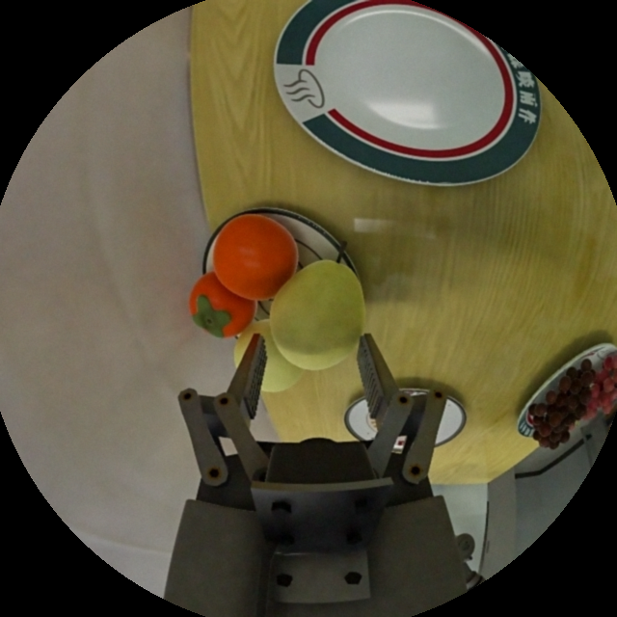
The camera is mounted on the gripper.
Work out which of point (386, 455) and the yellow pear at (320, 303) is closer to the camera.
Point (386, 455) is in front.
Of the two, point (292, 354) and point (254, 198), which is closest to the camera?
Closer: point (292, 354)
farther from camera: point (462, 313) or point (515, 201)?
Point (462, 313) is further away.
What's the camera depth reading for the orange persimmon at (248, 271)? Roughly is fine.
Somewhere near 15 centimetres.
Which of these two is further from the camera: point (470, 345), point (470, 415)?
It's point (470, 415).
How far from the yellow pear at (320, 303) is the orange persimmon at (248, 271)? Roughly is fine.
Around 6 centimetres.
